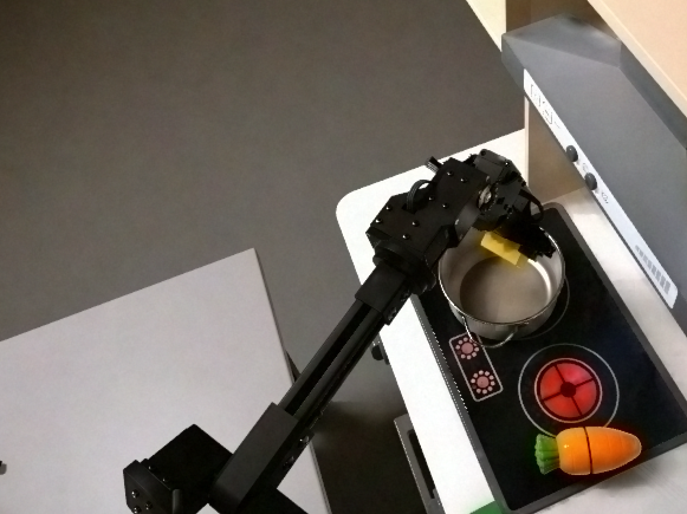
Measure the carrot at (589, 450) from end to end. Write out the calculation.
True size ~ 8.8 cm
Edge pixels: (535, 450), (640, 450)
Size in the image = 640 - 535 = 105 px
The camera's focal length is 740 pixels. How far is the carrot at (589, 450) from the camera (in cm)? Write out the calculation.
Depth = focal length * true size / size in the image = 740 * 8.8 / 105 = 62.0 cm
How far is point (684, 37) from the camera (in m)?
0.393
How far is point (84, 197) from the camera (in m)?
1.600
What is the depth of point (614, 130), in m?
0.485
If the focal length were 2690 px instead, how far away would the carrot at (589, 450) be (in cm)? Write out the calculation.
Depth = focal length * true size / size in the image = 2690 * 8.8 / 105 = 225.4 cm
